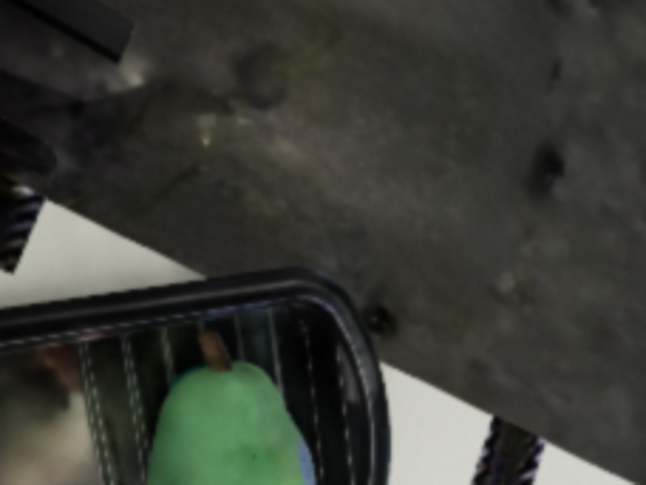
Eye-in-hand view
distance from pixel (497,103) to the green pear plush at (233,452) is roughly one hundred thirty-nine centimetres
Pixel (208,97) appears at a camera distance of one hundred four centimetres.
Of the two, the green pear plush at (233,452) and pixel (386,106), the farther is pixel (386,106).
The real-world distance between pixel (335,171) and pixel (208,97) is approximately thirty-two centimetres.
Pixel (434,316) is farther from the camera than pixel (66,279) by one hundred ten centimetres.
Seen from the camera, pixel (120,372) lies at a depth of twenty centimetres.
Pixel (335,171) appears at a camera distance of one hundred eighteen centimetres.
